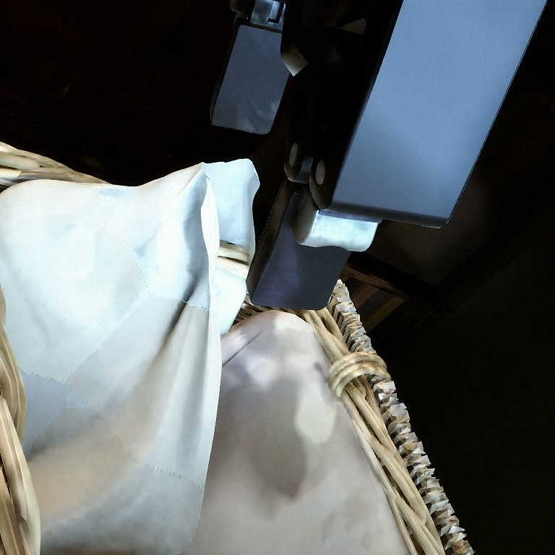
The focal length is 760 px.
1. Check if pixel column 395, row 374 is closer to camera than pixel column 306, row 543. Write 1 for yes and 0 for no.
0
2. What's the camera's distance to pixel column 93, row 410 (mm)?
464 millimetres
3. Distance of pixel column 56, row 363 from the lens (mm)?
437 millimetres
